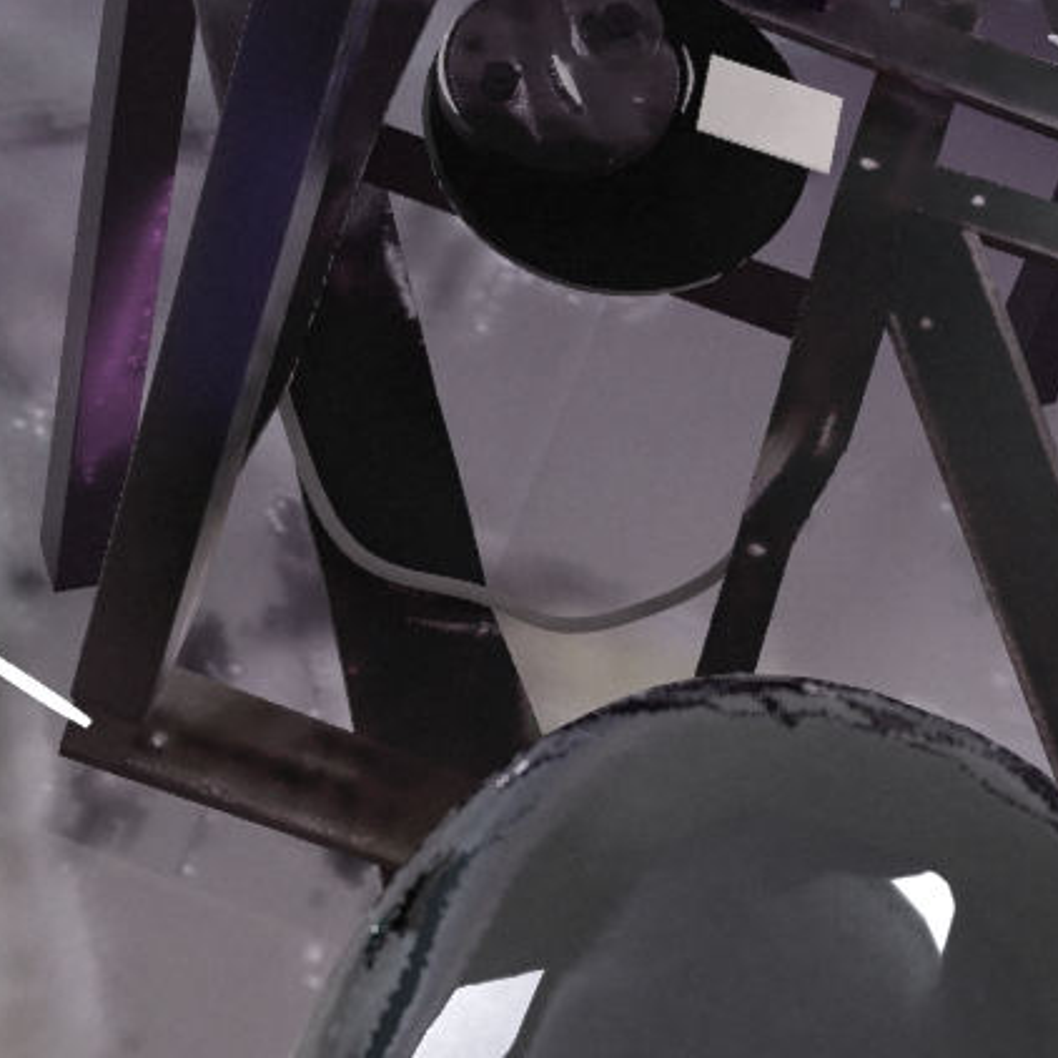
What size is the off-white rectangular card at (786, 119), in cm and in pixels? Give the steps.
Physical size ≈ 4.3 cm
Edges: (704, 92), (834, 136)
Size in pixels = sqrt((834 - 704)^2 + (136 - 92)^2) = 137 px
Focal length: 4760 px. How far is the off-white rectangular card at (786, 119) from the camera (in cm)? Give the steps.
Depth = focal length * physical size / size in pixels = 4760 * 4.3 / 137 = 149.4 cm
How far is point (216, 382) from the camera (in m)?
1.286
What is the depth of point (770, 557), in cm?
149.4
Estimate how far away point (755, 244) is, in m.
1.486
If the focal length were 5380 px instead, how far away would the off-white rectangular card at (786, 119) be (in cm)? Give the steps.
Depth = focal length * physical size / size in pixels = 5380 * 4.3 / 137 = 168.9 cm
